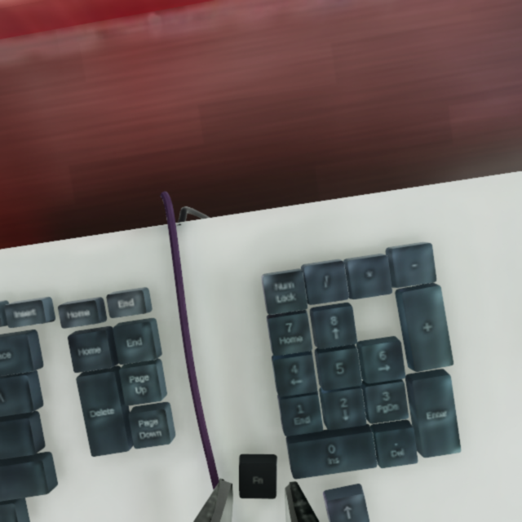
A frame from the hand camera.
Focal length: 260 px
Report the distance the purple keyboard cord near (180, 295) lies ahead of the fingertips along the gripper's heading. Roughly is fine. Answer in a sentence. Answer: Only counting the approach direction, the purple keyboard cord near (180, 295) is forward of the fingertip plane by 3 cm.
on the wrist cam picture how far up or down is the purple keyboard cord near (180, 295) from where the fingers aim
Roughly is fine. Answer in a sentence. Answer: To line the gripper up with the purple keyboard cord near (180, 295) in its own frame, it must move 6 cm up.
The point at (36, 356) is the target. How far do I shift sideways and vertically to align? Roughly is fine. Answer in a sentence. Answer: Centering the claw on the point at (36, 356) means moving it 9 cm left and 4 cm up.
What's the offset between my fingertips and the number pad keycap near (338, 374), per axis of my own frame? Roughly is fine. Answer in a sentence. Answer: The three-part move needed to put the fingertips on the number pad keycap near (338, 374) is 3 cm right, 3 cm up and 2 cm forward.
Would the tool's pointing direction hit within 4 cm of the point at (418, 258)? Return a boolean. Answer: false
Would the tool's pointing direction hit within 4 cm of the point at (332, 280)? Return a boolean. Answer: false
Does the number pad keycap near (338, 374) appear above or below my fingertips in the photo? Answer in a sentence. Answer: In the photo, the number pad keycap near (338, 374) is above the fingertips.
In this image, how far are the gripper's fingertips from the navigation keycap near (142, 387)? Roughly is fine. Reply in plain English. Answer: Straight-line range from the fingertips to the navigation keycap near (142, 387): 6 cm.
